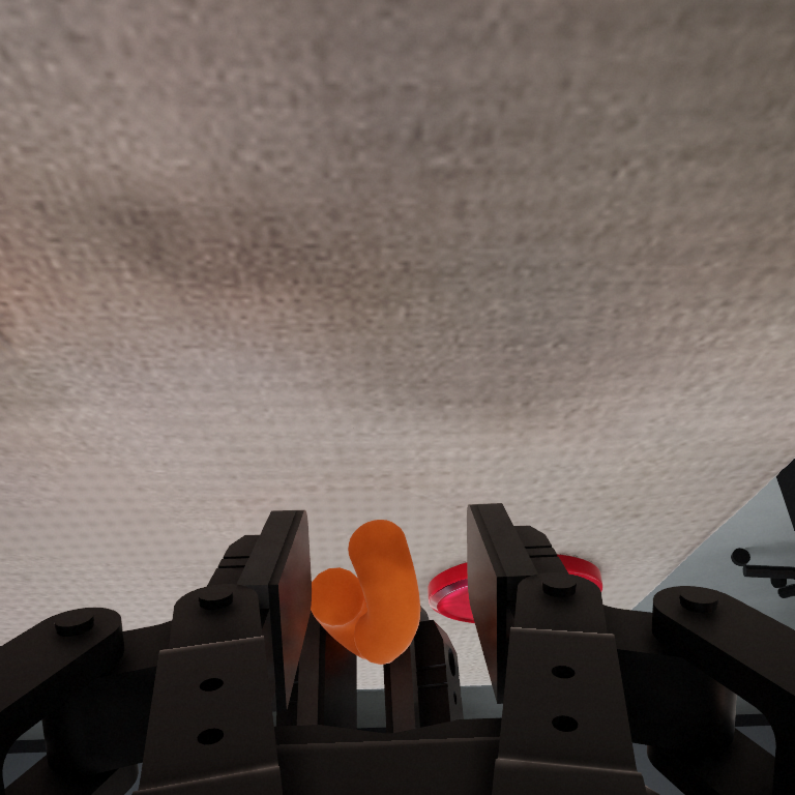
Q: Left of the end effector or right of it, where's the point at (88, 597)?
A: left
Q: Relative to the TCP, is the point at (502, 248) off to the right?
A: Yes
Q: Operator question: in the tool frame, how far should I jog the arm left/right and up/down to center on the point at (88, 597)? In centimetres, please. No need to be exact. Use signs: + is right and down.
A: -17, 14
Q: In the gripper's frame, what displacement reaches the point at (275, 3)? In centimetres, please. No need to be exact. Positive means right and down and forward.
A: -2, -11, 1
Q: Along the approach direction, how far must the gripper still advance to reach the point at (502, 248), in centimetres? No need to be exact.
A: 7
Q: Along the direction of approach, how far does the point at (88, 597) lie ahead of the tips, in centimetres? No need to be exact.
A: 26
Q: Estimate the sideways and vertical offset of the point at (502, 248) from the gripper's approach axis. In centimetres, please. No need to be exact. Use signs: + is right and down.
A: 3, -6
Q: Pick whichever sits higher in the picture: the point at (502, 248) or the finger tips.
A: The point at (502, 248)
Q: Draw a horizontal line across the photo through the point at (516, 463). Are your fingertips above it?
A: No
